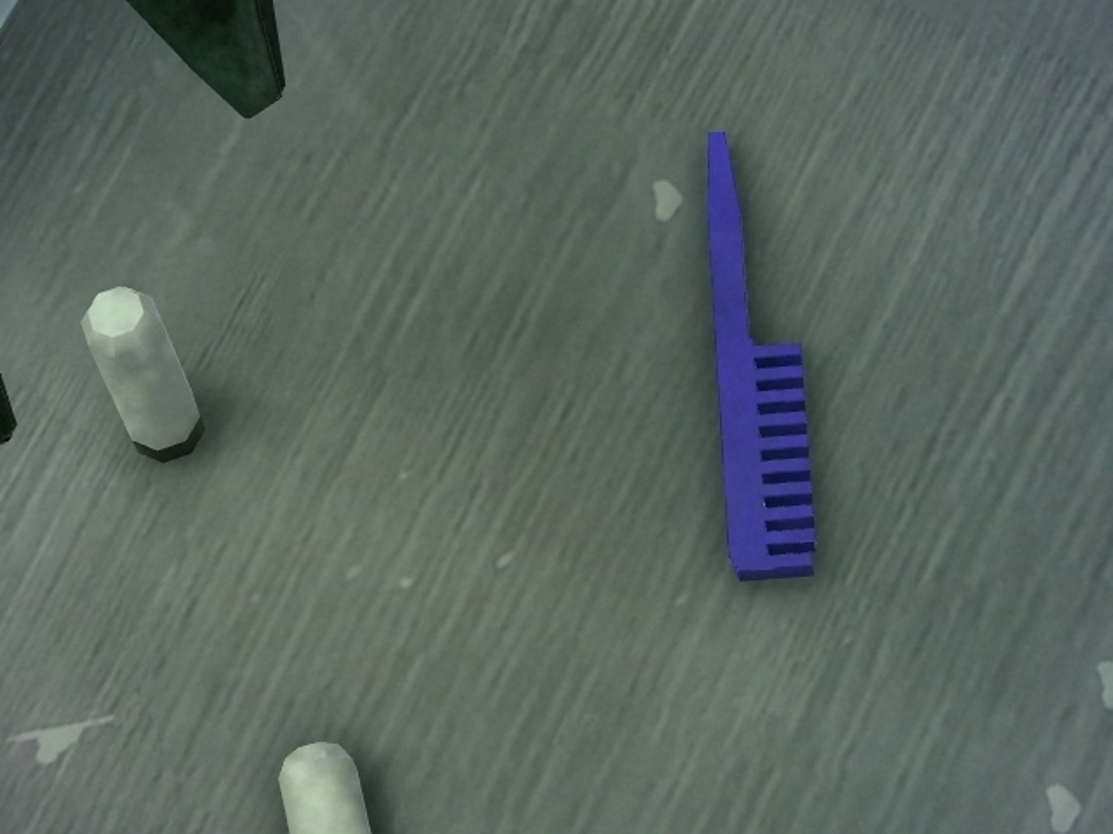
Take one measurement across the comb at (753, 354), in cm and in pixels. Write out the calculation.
Physical size ≈ 2.0 cm
Endpoints: (716, 357), (801, 352)
Size in the image = √((801 - 716)² + (357 - 352)²) = 85 px
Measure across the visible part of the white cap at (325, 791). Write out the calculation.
Physical size ≈ 1.7 cm
Endpoints: (283, 800), (359, 784)
Size in the image = √((359 - 283)² + (800 - 784)²) = 78 px
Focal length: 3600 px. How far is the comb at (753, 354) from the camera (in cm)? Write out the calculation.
Depth = focal length · physical size / size in the image = 3600 · 2.0 / 85 = 84.7 cm
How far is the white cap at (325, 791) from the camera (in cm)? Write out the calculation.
Depth = focal length · physical size / size in the image = 3600 · 1.7 / 78 = 78.5 cm
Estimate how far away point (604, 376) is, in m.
0.852
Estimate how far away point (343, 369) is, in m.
0.861
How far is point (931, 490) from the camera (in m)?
0.829
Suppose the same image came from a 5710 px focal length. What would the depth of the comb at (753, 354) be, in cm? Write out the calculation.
Depth = focal length · physical size / size in the image = 5710 · 2.0 / 85 = 134.4 cm
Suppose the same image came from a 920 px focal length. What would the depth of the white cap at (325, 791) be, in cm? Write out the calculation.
Depth = focal length · physical size / size in the image = 920 · 1.7 / 78 = 20.1 cm
